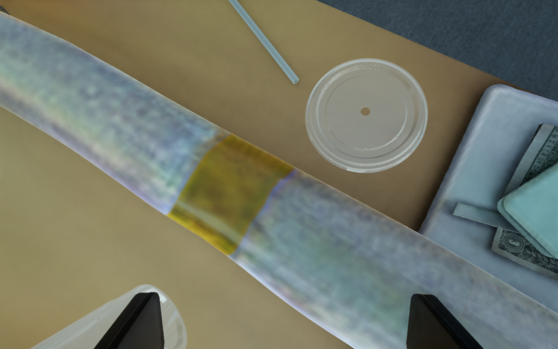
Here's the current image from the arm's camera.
Of the spot at pixel (153, 97) and the drinking straw at (235, 4), the one sitting further away is the drinking straw at (235, 4).
The depth of the spot at pixel (131, 136) is 17.0 cm.
Of the two, the spot at pixel (200, 130) and the spot at pixel (334, 24), the one nearest the camera is the spot at pixel (200, 130).
The distance from the drinking straw at (235, 4) to the spot at pixel (131, 136) is 16.3 cm.
